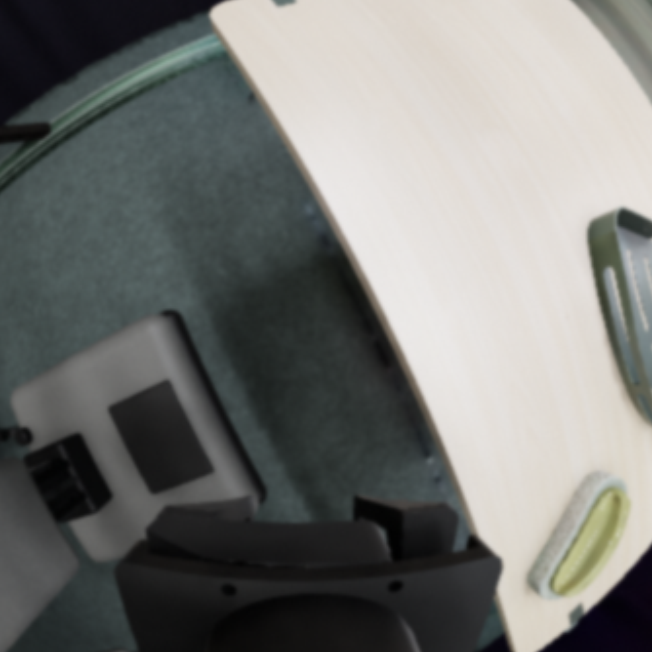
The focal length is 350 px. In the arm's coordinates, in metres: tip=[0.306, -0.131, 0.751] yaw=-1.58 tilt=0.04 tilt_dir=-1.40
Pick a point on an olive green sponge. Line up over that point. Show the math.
Olive green sponge: pixel (561, 561)
Spot straight below the gripper: (285, 376)
Gap right in the image ≈ 0.232 m
Gap up in the image ≈ -0.115 m
Image right, in the arm's axes = (cos(yaw), sin(yaw)) = (cos(-1.58), sin(-1.58)) = (-0.009, -1.000)
Image up, in the arm's axes = (-sin(yaw), cos(yaw)) = (1.000, -0.009)
Move = gap right × image right + gap up × image up = 0.232 × (-0.009, -1.000) + (-0.115) × (1.000, -0.009) = (-0.117, -0.231) m
Target = tip + move = (0.306, -0.131) + (-0.117, -0.231) = (0.189, -0.362) m
Length of the move = √((-0.117)² + (-0.231)²) = 0.259 m
Lined up already (within 0.02 m)? 0.259 ≥ 0.02, so no
